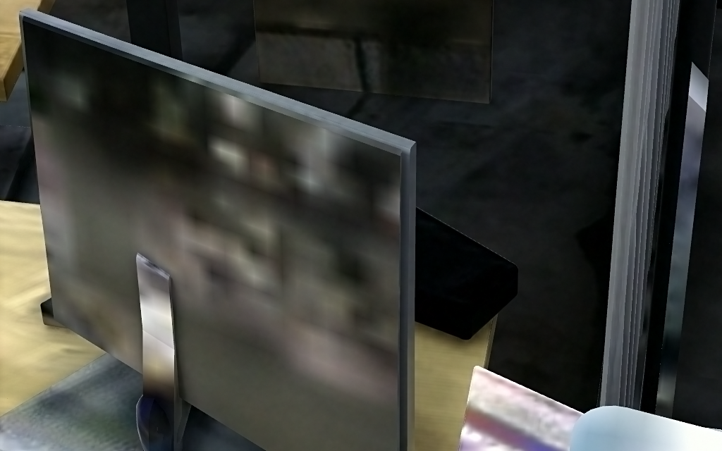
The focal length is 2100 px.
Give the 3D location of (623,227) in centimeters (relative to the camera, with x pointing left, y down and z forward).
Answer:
(-21.0, 0.2, 168.0)

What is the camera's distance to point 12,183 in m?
2.938

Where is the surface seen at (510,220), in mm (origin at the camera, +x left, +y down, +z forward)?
(-214, -8, 3007)

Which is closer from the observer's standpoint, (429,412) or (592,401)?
(429,412)

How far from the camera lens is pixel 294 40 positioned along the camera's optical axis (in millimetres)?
3185

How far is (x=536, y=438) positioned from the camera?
142.9 centimetres

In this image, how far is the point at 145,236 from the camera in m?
1.586

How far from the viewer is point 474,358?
5.823ft

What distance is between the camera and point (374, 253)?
147.7 cm

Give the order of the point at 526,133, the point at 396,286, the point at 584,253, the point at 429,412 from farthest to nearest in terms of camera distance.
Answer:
the point at 526,133
the point at 584,253
the point at 429,412
the point at 396,286

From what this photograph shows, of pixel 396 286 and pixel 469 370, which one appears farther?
pixel 469 370

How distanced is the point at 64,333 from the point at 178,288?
0.803 ft

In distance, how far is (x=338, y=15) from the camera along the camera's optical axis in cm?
313.9

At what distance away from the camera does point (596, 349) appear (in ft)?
9.224

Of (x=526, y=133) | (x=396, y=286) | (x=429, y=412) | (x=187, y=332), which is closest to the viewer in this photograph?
(x=396, y=286)

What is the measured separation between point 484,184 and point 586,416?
6.203 ft

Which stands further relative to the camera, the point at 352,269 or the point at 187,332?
the point at 187,332

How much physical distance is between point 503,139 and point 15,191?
72.9 cm

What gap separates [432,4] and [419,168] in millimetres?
242

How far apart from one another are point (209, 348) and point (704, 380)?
4.221 feet

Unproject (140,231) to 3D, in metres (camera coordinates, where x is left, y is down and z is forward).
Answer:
(0.167, 0.005, 1.586)

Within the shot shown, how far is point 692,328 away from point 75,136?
4.736 ft

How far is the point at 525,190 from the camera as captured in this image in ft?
10.018
